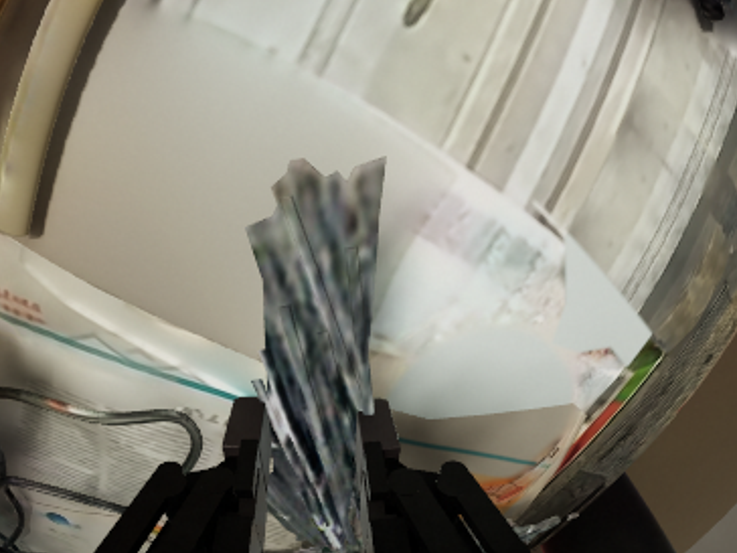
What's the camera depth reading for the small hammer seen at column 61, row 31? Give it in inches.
approx. 3.7 inches

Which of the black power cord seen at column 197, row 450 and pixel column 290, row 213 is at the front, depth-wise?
pixel column 290, row 213

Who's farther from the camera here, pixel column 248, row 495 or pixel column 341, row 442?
pixel column 341, row 442

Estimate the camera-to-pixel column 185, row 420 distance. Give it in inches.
approx. 6.6 inches

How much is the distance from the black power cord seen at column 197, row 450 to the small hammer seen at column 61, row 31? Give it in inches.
approx. 7.5 inches

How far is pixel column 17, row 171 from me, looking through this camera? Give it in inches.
approx. 4.3 inches

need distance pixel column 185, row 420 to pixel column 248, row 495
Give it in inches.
approx. 4.6 inches

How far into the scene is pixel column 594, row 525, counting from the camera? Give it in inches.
approx. 12.9 inches

